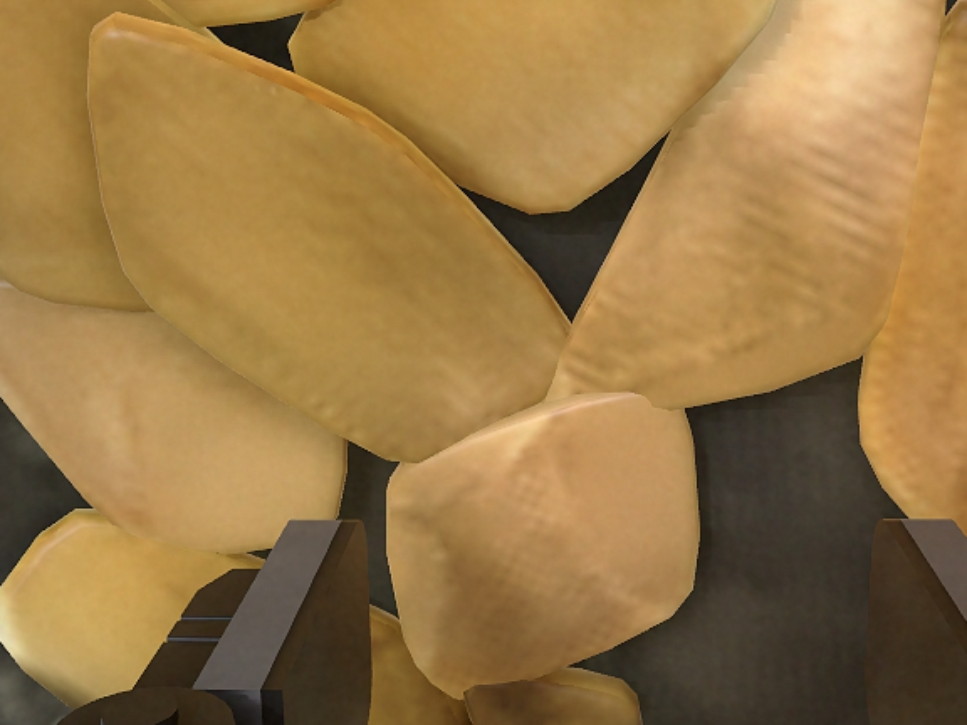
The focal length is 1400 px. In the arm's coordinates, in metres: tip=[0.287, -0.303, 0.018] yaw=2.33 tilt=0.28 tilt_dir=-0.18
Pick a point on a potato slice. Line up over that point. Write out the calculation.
Potato slice: at (511, 527)
Spot straight below the gripper: (672, 475)
Error right in the image ≈ -0.018 m
Error up in the image ≈ -0.007 m
Image right, in the arm's axes = (cos(yaw), sin(yaw)) = (cos(2.33), sin(2.33)) = (-0.688, 0.725)
Image up, in the arm's axes = (-sin(yaw), cos(yaw)) = (-0.725, -0.688)
Move = error right · image right + error up · image up = -0.018 · (-0.688, 0.725) + (-0.007) · (-0.725, -0.688) = (0.017, -0.008) m
Goal = tip + move = (0.287, -0.303) + (0.017, -0.008) = (0.304, -0.311) m
Distance to move = √(0.017² + (-0.008)²) = 0.019 m
Lined up to begin with (within 0.02 m)? 0.019 < 0.02, so yes
